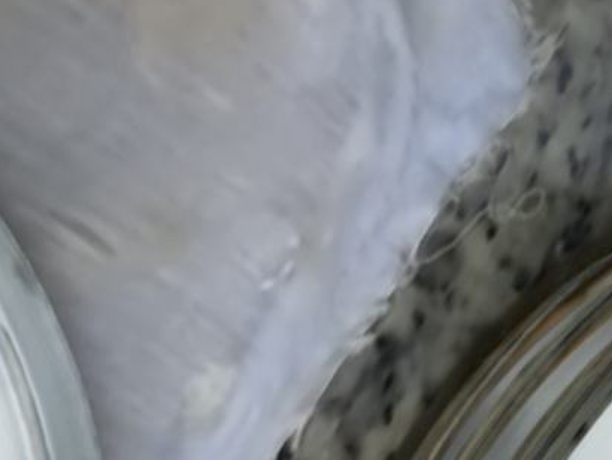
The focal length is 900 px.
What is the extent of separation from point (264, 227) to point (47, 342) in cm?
6.3

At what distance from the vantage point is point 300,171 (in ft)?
0.741

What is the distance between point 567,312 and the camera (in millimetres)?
312

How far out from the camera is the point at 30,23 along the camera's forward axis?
0.178 m

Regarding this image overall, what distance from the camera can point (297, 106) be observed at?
0.722ft

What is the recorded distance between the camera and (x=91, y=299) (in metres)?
0.202

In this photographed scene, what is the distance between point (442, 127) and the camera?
0.824 ft

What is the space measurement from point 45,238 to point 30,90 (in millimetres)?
31

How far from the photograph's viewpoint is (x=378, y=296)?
253 mm

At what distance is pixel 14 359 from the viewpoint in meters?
0.193

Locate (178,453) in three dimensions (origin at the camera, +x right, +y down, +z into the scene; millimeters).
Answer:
(-32, 56, 227)

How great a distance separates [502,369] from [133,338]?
139 mm

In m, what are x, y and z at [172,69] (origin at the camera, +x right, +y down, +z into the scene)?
(-0.029, -0.035, 0.198)

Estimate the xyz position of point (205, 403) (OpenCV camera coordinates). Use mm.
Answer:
(-25, 44, 228)

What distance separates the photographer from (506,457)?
11.39 inches

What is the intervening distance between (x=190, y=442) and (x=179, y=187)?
67 mm

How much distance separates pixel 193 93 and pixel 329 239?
0.187 feet

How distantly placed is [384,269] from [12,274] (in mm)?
110
